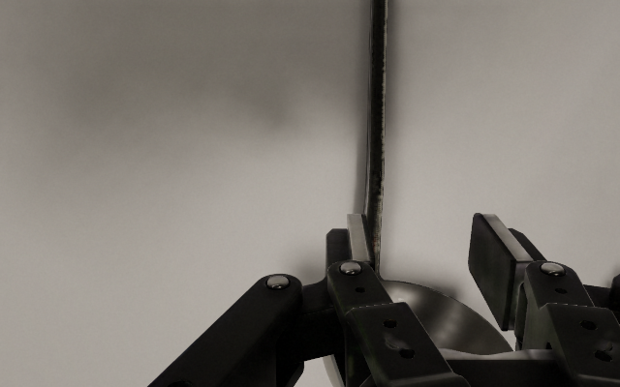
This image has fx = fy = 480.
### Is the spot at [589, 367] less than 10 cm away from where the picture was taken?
yes

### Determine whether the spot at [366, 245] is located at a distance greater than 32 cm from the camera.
no

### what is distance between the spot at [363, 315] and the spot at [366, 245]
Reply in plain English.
Somewhere around 4.5 cm.

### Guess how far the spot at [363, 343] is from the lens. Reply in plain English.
The depth is 8.9 cm.

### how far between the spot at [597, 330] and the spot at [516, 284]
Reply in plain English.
Approximately 4.1 cm.

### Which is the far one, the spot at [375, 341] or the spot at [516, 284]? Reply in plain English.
My answer is the spot at [516, 284].

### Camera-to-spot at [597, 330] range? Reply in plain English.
Around 8.8 cm.

